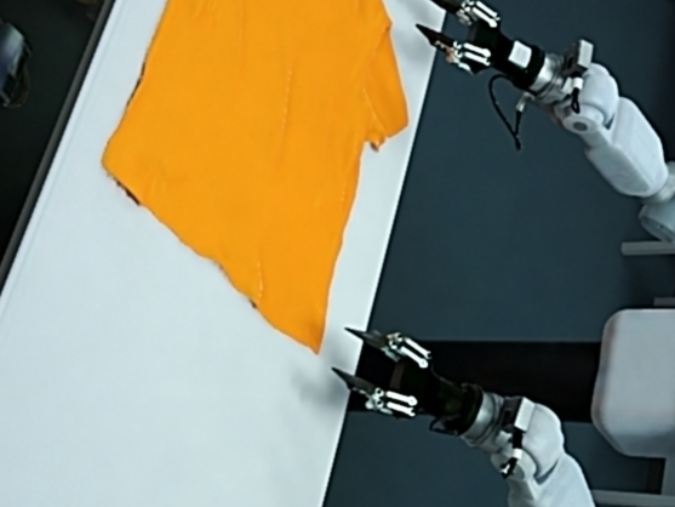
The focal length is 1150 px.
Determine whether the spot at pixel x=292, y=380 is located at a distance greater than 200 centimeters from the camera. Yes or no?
No.
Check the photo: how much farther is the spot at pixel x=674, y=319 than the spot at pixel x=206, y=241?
38 centimeters.
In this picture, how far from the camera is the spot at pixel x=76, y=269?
115 centimeters.
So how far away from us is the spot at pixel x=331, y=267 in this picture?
154 centimeters.
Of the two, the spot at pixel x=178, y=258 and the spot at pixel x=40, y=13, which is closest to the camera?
The spot at pixel x=178, y=258.
